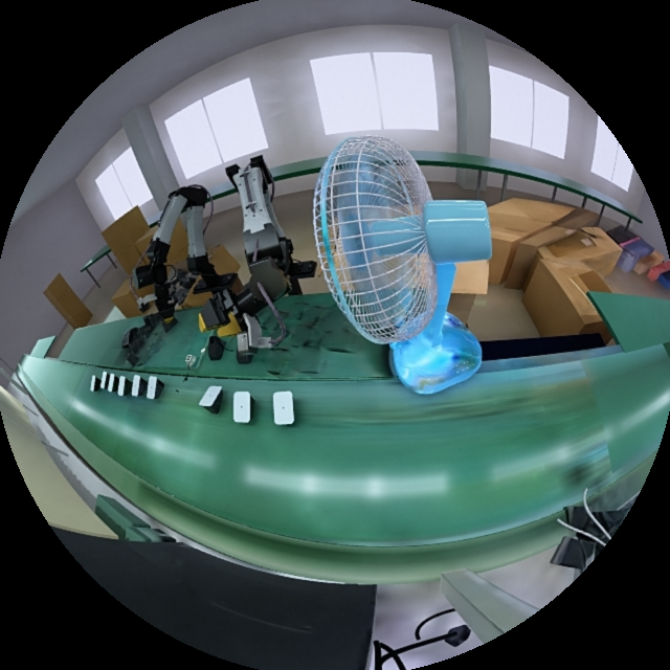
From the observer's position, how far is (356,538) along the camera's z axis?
0.309 m

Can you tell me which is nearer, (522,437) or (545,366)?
(522,437)

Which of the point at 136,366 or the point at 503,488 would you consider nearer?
the point at 503,488

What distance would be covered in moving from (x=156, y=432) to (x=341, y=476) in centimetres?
52.4

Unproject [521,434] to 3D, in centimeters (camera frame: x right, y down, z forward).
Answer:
(39.4, 21.1, 35.8)

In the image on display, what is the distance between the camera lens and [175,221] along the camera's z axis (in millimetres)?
619

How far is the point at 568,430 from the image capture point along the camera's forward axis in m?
0.320

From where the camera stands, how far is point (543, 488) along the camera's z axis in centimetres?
27.0

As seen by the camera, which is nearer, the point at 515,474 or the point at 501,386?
the point at 515,474

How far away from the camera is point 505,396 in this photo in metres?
0.421

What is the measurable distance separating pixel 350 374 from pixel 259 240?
0.342 meters

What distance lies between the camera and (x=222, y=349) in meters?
0.623

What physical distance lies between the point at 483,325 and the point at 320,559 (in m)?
1.586

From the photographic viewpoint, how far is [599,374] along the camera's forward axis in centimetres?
36.2

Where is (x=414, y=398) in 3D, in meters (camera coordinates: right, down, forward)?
(0.167, 0.133, 0.468)

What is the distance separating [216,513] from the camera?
356 millimetres

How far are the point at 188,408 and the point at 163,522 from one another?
0.320 meters
